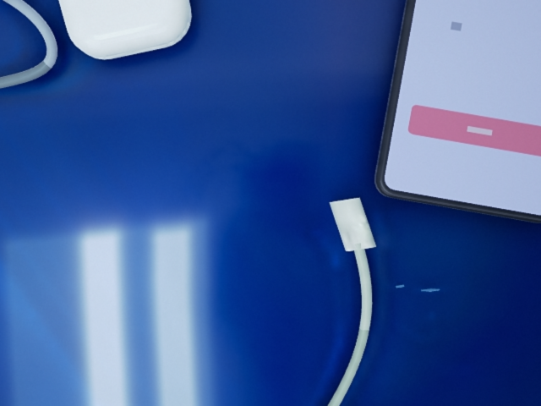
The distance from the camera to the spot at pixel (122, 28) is 12.6 inches.
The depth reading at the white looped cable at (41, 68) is 13.2 inches.
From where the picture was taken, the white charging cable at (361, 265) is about 13.2 inches away.
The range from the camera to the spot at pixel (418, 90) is 13.2 inches.
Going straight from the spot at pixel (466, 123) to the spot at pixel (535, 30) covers 1.9 inches.
